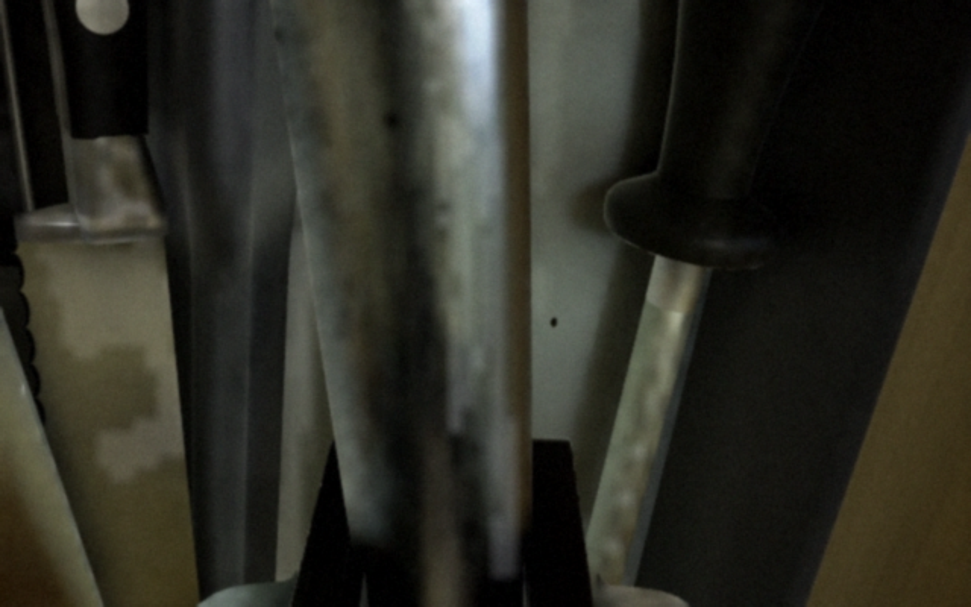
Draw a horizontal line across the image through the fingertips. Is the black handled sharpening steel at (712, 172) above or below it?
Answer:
Above
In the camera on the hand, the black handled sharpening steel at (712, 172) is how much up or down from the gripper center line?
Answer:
1.2 inches up
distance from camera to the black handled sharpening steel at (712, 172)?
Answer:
6.7 inches
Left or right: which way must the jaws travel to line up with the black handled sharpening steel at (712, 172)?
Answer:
Right
